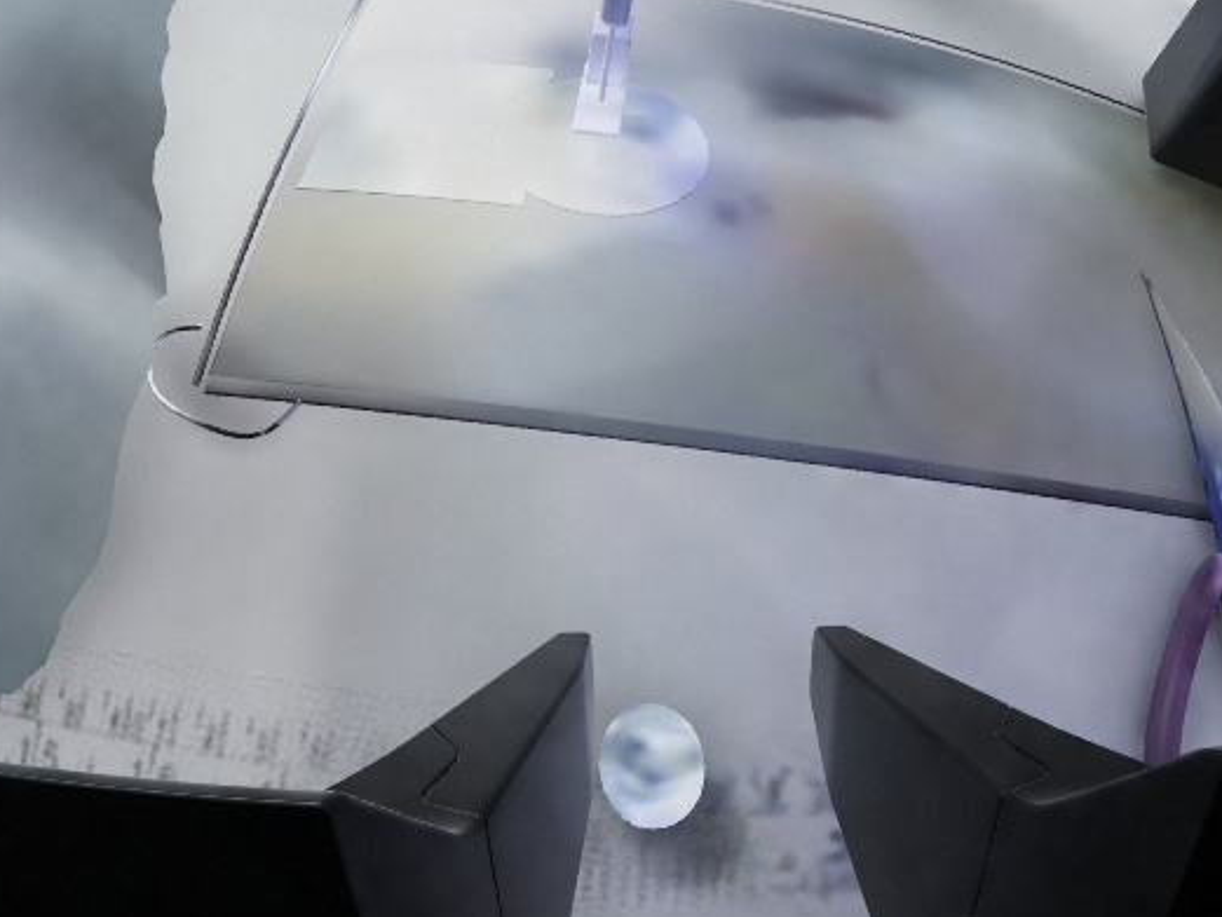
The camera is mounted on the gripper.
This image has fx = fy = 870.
[request] What distance separates the shiny silver disc at (641, 763) from the camera, in cm? Leave out the unit.
[reply] 14.0
[request] Find the true width of the shiny silver disc at (641, 763). [cm] Leave out the unit.
[reply] 1.7
